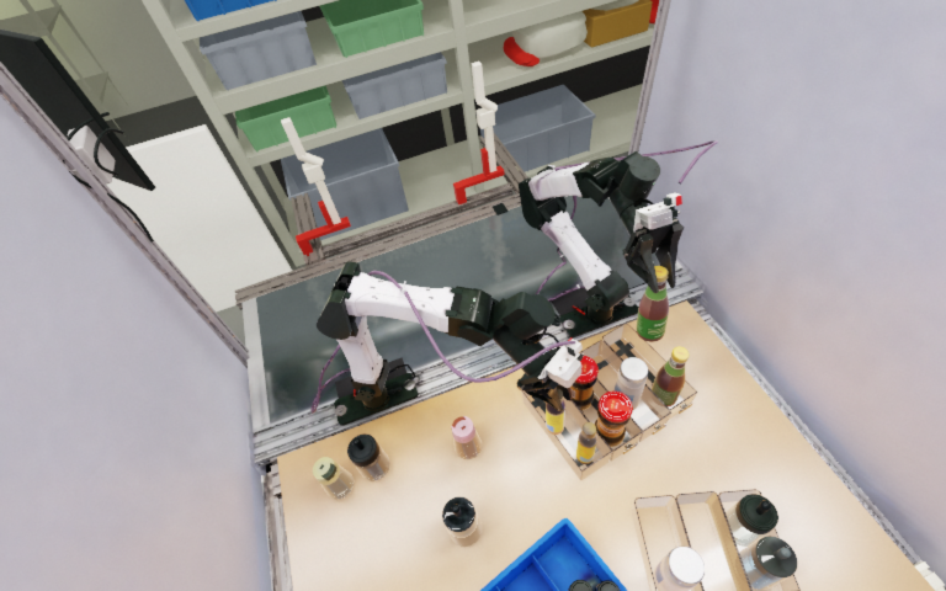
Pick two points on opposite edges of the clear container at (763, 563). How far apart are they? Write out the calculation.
Physical size ≈ 9.0 cm
Edges: (746, 572), (792, 549)
Apparent size = sqrt((792 - 746)^2 + (572 - 549)^2) = 51 px
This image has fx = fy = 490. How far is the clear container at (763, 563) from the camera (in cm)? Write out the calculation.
Distance = focal length * physical size / apparent size = 490 * 9.0 / 51 = 86.5 cm
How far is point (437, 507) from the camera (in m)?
1.04
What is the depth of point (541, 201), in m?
1.21
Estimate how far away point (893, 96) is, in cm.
73.5
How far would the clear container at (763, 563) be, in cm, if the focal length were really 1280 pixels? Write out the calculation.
Distance = focal length * physical size / apparent size = 1280 * 9.0 / 51 = 225.9 cm
